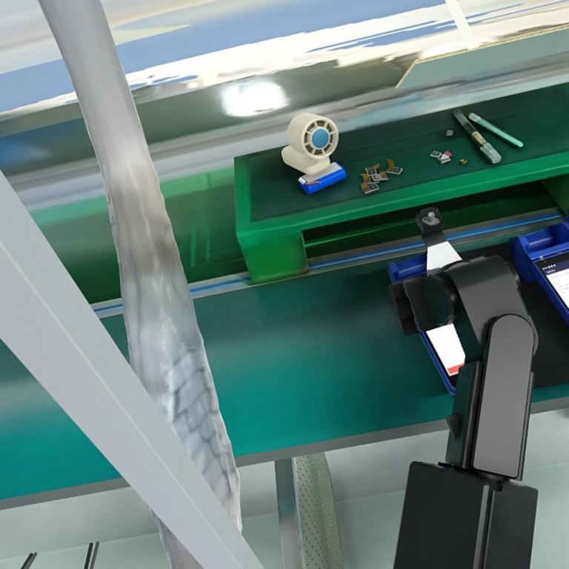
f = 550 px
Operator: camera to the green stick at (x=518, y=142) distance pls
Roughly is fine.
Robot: 84 centimetres
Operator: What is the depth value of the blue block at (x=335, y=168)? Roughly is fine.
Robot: 88 centimetres
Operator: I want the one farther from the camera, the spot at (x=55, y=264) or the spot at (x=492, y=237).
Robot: the spot at (x=492, y=237)
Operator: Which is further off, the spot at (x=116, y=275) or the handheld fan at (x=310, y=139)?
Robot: the spot at (x=116, y=275)
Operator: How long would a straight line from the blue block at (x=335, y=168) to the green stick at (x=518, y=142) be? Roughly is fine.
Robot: 28 centimetres
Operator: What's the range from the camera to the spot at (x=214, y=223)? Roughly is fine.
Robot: 105 centimetres
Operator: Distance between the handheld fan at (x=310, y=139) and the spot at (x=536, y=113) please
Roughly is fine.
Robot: 40 centimetres
